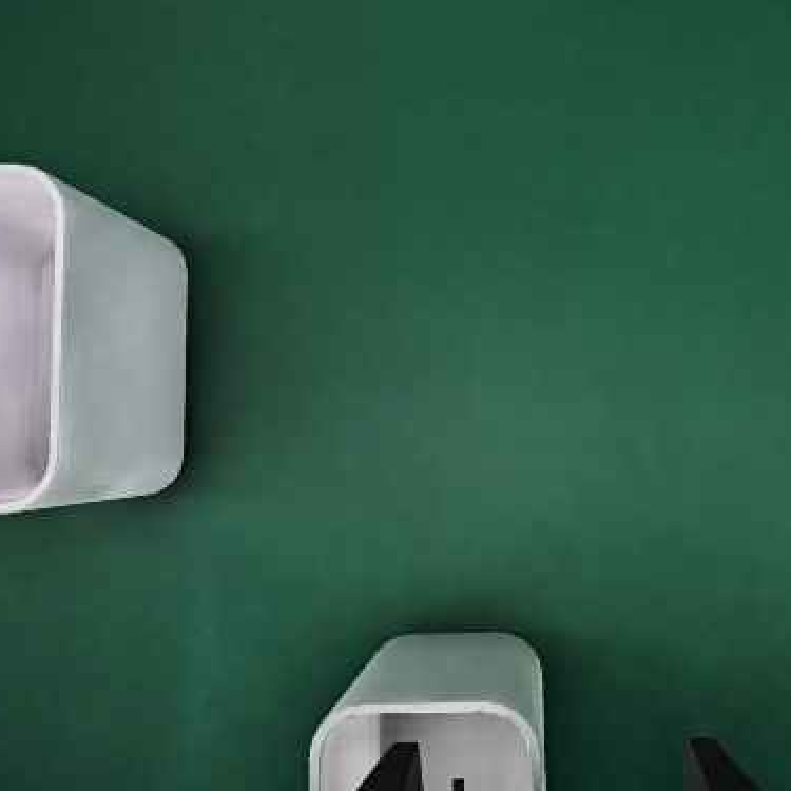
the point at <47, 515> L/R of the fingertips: left
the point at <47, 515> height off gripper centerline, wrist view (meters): 0.002 up
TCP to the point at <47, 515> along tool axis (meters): 0.057
